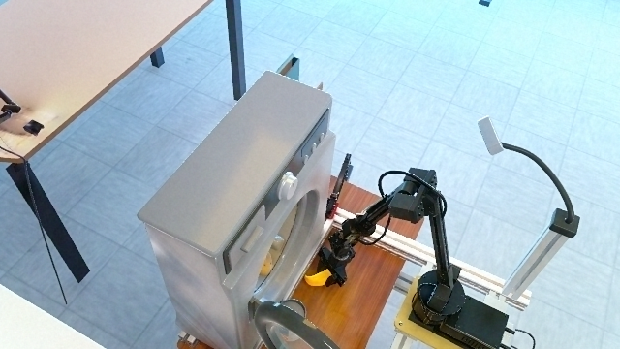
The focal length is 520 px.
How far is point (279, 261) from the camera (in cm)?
115.1
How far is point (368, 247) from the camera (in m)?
1.306
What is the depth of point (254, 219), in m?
0.799
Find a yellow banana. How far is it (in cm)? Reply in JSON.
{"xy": [317, 280], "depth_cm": 121.4}
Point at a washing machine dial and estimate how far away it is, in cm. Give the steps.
Position in the image: (291, 185)
Endpoints: (280, 199), (292, 175)
Apparent size = √((292 - 280)² + (199 - 175)²) = 27 px
Physical size ≈ 4.7 cm
Distance from the camera = focal length · physical size / apparent size = 520 · 4.7 / 27 = 90.5 cm
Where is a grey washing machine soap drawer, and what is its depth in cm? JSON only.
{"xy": [249, 231], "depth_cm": 79.9}
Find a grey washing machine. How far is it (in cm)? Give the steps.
Position in the image: (209, 308)
Endpoints: (176, 312), (311, 86)
Apparent size = √((311 - 176)² + (312 - 86)²) = 263 px
Physical size ≈ 49.5 cm
Distance from the camera = focal length · physical size / apparent size = 520 · 49.5 / 263 = 97.9 cm
